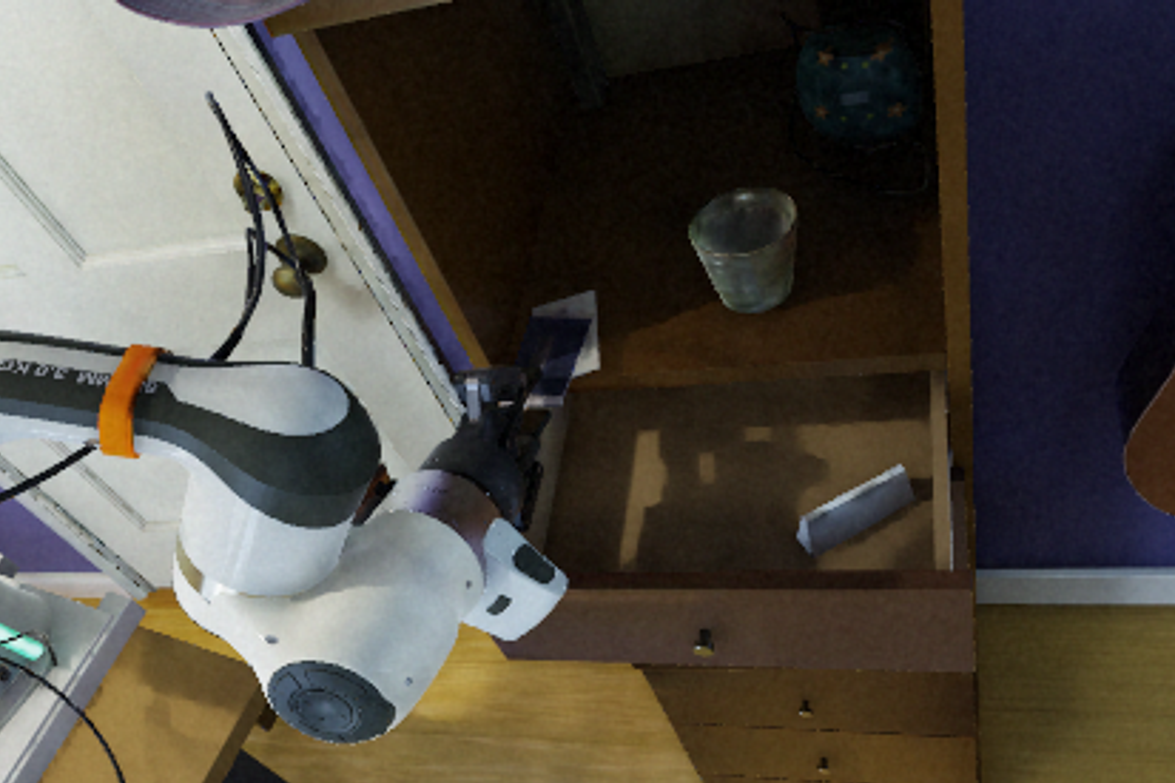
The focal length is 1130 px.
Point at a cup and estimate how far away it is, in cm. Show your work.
Position in the image: (752, 246)
Edges: (742, 187), (742, 312)
Apparent size = 312 - 187 = 125 px
Physical size ≈ 9.3 cm
Depth = focal length × physical size / apparent size = 1130 × 9.3 / 125 = 84.1 cm
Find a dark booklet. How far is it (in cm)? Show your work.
Position in the image: (570, 326)
Edges: (517, 351), (597, 347)
Apparent size = √((597 - 517)² + (351 - 347)²) = 80 px
Physical size ≈ 6.6 cm
Depth = focal length × physical size / apparent size = 1130 × 6.6 / 80 = 93.2 cm
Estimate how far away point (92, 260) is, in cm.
155.3
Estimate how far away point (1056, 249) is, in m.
1.226
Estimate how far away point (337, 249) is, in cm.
143.3
